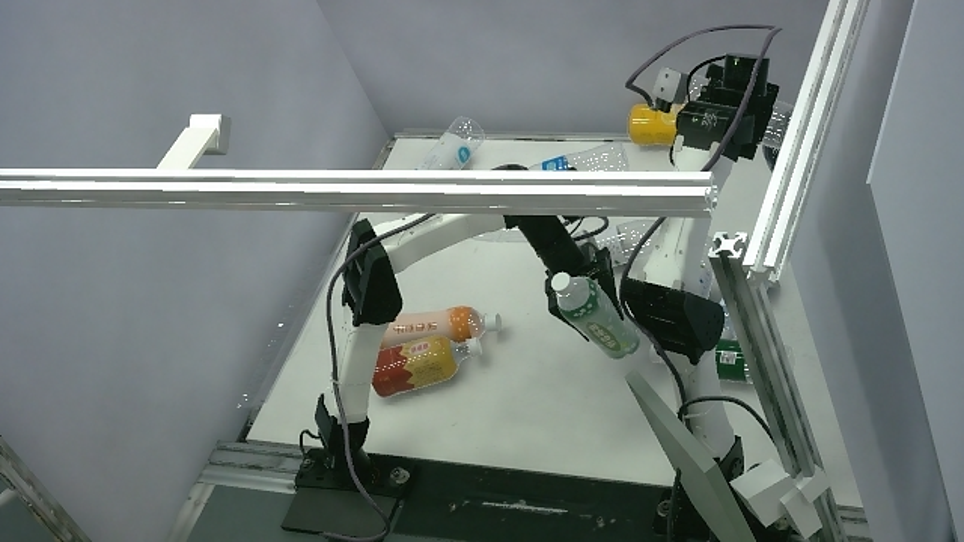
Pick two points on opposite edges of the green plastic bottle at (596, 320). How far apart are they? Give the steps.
Actual size ≈ 6.0 cm
Endpoints: (583, 334), (612, 305)
Size in the image = √((612 − 583)² + (334 − 305)²) = 41 px
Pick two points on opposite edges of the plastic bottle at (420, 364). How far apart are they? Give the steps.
Actual size ≈ 7.6 cm
Endpoints: (414, 340), (427, 385)
Size in the image = √((427 − 414)² + (385 − 340)²) = 47 px
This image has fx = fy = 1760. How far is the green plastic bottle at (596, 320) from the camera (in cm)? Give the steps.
Depth = focal length × actual size / size in the image = 1760 × 6.0 / 41 = 257.6 cm
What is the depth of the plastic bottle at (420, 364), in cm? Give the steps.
Depth = focal length × actual size / size in the image = 1760 × 7.6 / 47 = 284.6 cm
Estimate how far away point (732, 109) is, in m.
2.197
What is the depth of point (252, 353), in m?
3.029
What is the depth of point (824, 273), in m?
1.750
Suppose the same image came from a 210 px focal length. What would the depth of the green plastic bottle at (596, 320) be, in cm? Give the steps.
Depth = focal length × actual size / size in the image = 210 × 6.0 / 41 = 30.7 cm
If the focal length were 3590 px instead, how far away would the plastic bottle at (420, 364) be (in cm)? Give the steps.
Depth = focal length × actual size / size in the image = 3590 × 7.6 / 47 = 580.5 cm
